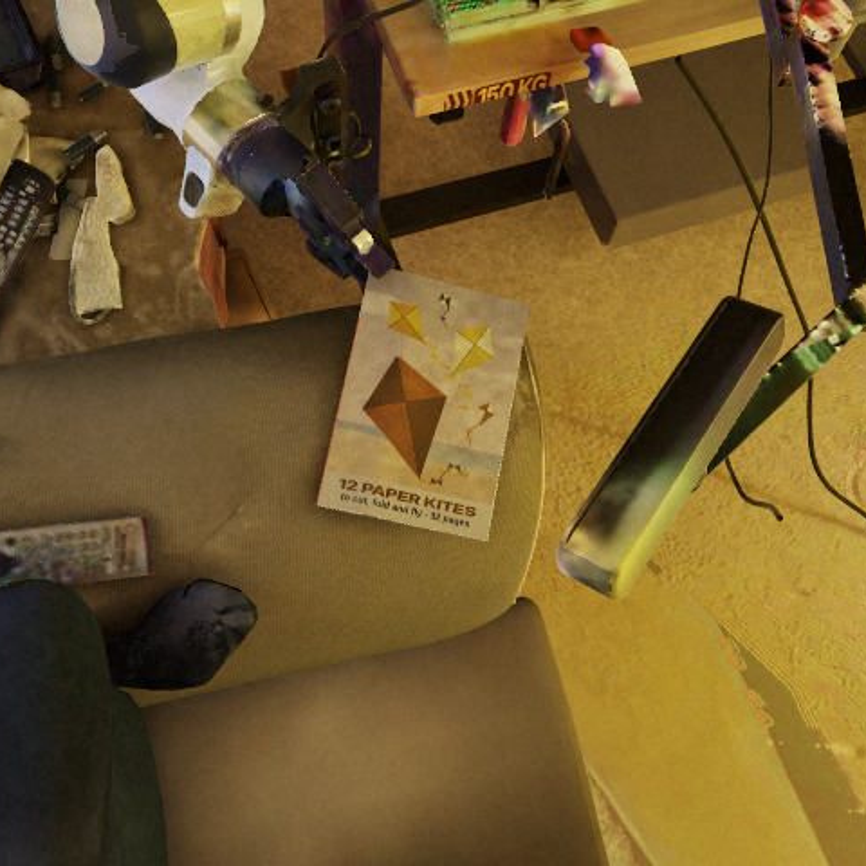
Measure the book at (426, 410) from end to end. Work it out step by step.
Physical size: about 22.8 cm
Opposite edges: (401, 523), (454, 285)
Apparent size = sqrt((454 - 401)^2 + (523 - 285)^2) = 244 px
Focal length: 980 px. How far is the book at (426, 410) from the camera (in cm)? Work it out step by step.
Depth = focal length * physical size / apparent size = 980 * 22.8 / 244 = 91.6 cm
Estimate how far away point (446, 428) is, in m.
0.881
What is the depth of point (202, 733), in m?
0.999
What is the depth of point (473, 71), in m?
0.928
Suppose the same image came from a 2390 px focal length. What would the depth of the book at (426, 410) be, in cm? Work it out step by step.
Depth = focal length * physical size / apparent size = 2390 * 22.8 / 244 = 223.3 cm
